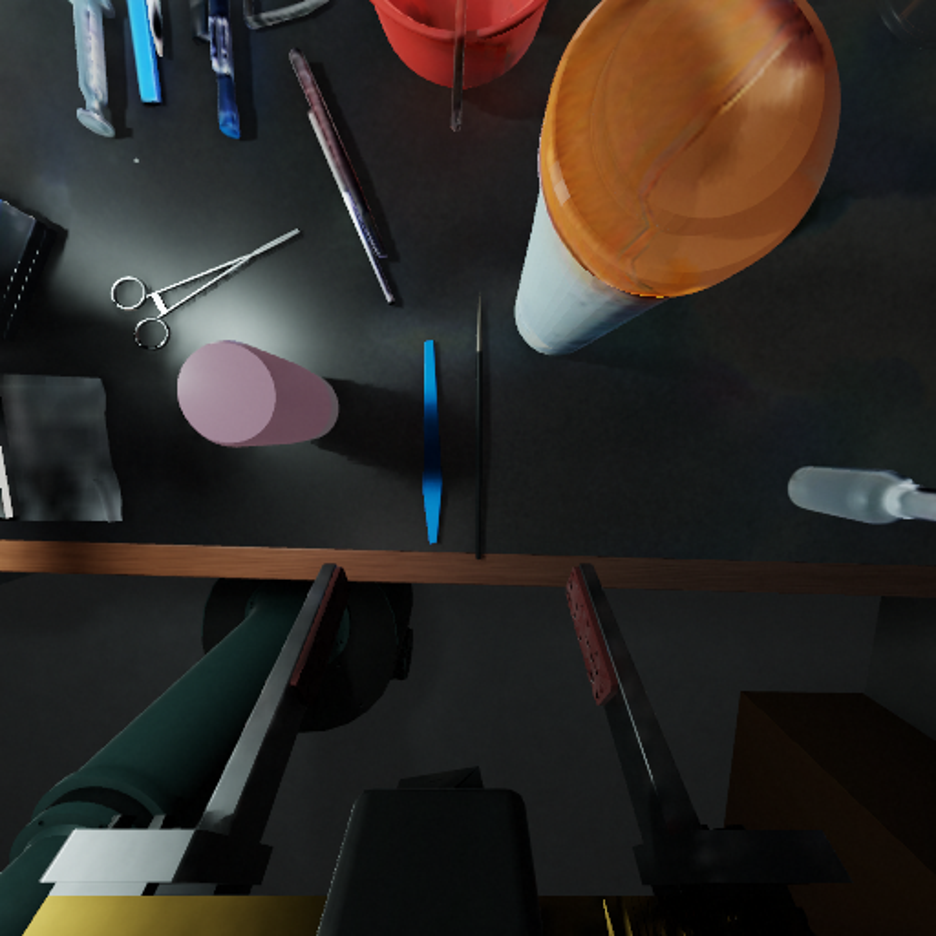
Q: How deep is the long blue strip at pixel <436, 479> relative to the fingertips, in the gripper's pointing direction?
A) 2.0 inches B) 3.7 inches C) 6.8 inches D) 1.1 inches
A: B
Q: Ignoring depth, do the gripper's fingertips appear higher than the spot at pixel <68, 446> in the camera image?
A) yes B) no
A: B
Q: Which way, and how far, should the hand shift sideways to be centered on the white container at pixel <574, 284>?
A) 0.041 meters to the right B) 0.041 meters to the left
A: A
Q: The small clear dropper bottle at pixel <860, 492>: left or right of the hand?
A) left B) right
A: B
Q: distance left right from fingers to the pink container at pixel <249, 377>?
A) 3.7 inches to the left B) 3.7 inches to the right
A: A
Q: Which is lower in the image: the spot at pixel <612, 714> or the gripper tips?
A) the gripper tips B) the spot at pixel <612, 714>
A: B
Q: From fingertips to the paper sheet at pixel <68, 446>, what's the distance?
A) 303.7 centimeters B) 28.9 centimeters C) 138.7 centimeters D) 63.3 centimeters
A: B
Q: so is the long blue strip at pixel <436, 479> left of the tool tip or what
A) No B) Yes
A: B
